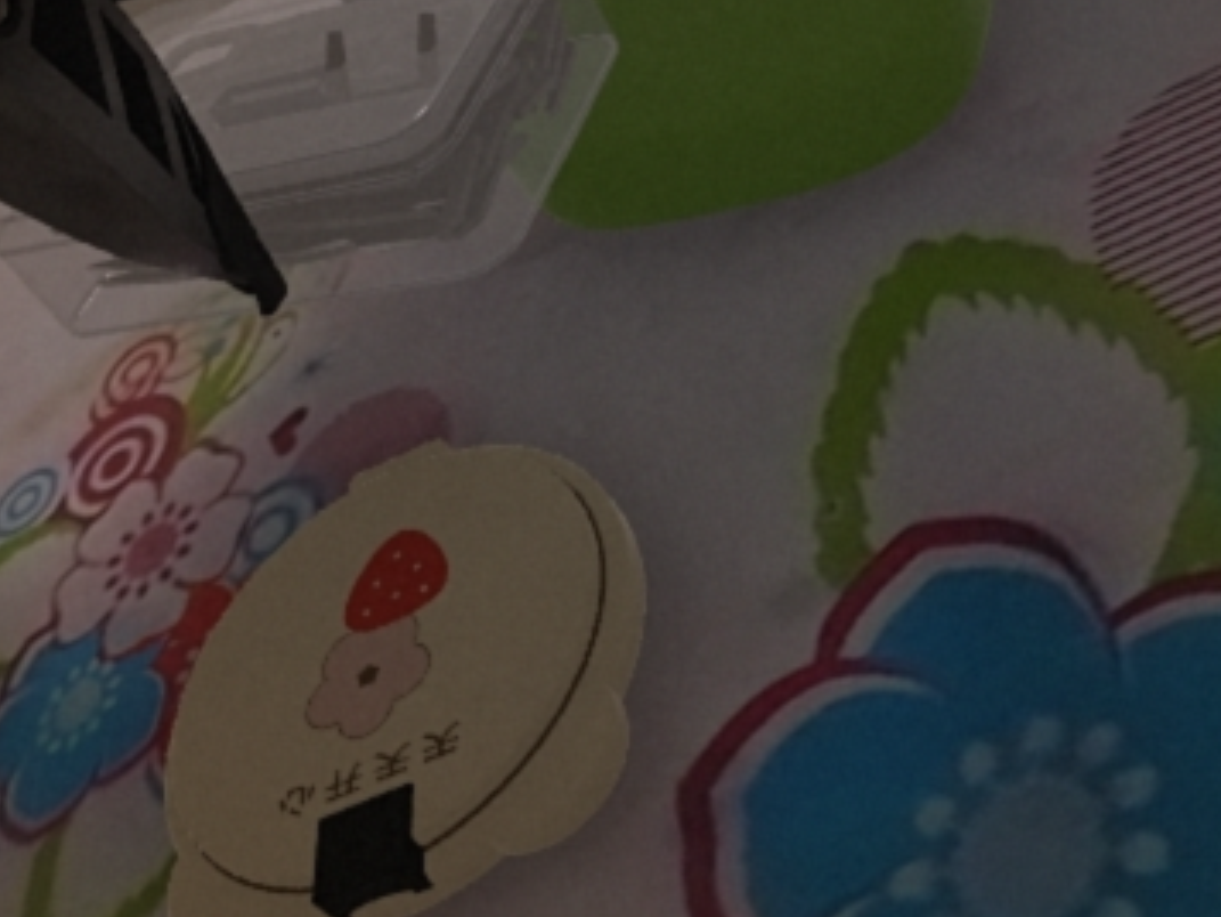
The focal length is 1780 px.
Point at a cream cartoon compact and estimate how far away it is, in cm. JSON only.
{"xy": [377, 672], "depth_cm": 25.5}
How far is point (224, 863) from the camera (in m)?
0.24
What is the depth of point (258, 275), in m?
0.25
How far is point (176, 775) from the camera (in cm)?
25.9
